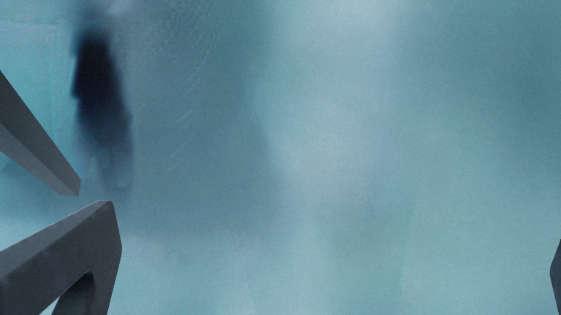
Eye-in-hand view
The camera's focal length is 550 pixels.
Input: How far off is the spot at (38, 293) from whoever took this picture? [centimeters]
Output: Roughly 8.3 centimetres from the viewpoint.
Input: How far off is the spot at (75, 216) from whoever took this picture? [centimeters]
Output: Roughly 10.0 centimetres from the viewpoint.
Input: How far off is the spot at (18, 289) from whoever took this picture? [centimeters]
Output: Roughly 7.8 centimetres from the viewpoint.
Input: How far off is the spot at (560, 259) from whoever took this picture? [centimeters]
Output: Roughly 10.9 centimetres from the viewpoint.
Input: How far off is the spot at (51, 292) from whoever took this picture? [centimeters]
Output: Roughly 8.7 centimetres from the viewpoint.
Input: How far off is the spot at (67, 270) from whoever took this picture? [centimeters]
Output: Roughly 9.2 centimetres from the viewpoint.
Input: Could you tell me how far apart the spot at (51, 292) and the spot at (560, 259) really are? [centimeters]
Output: Estimated: 9.4 centimetres.
